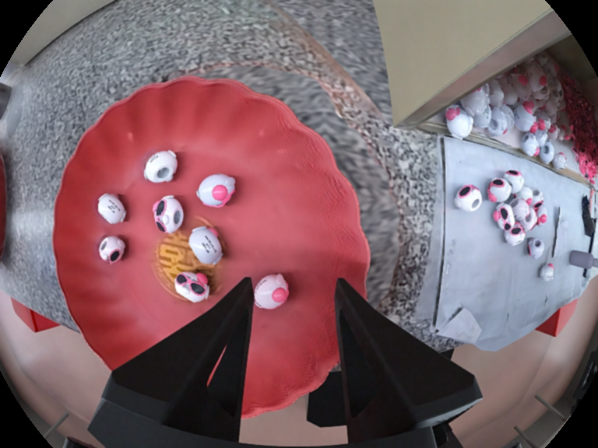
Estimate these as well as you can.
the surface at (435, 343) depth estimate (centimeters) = 18
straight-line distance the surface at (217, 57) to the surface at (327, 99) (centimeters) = 11
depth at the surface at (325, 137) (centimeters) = 17
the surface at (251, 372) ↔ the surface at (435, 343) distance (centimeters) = 18
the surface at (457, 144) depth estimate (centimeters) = 16
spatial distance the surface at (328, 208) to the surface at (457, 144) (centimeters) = 14
